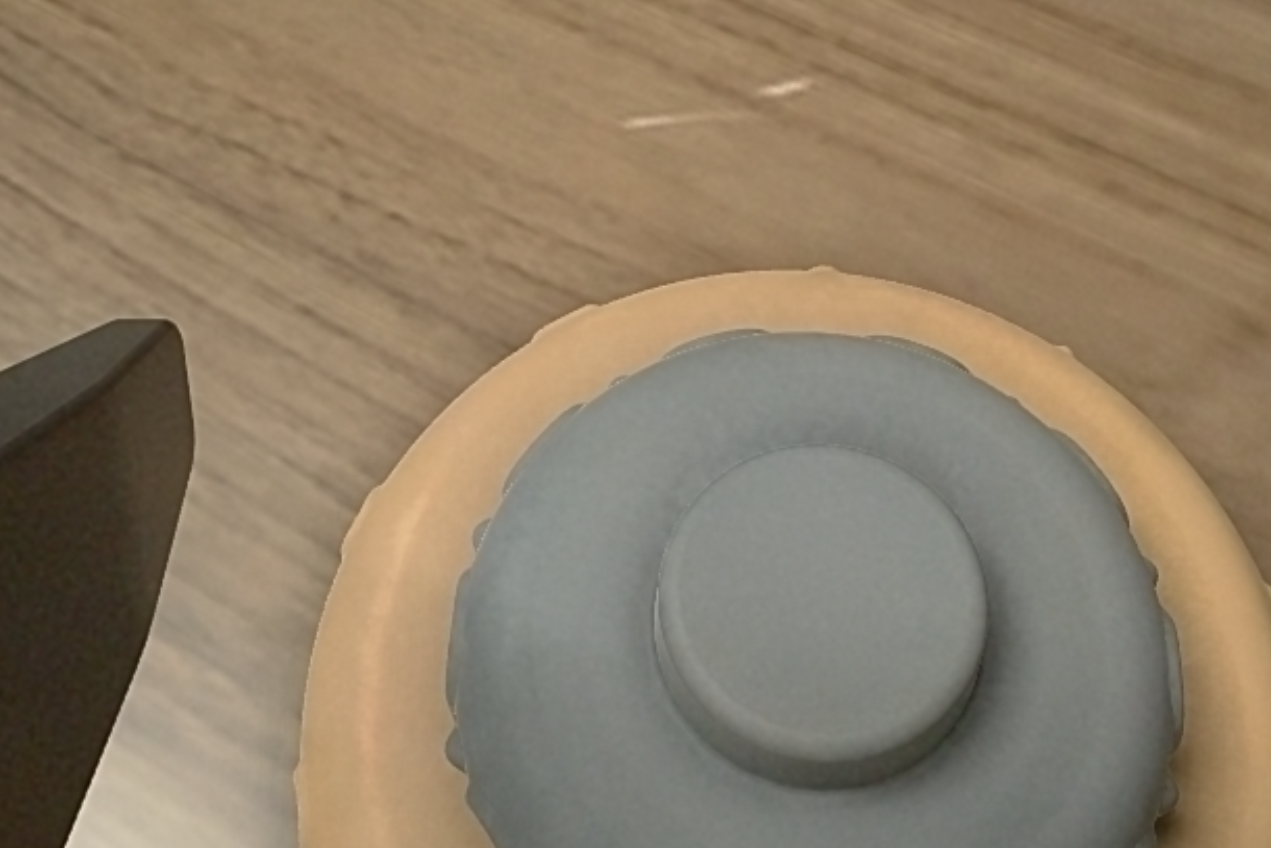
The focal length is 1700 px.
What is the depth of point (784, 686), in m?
0.127
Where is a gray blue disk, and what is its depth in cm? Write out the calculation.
Position in the image: (888, 780)
Edges: (443, 680), (1183, 680)
Size in the image = 1183 − 443 = 740 px
True size ≈ 6.0 cm
Distance = focal length × true size / size in the image = 1700 × 6.0 / 740 = 13.8 cm
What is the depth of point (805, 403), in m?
0.149
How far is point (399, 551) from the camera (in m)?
0.162
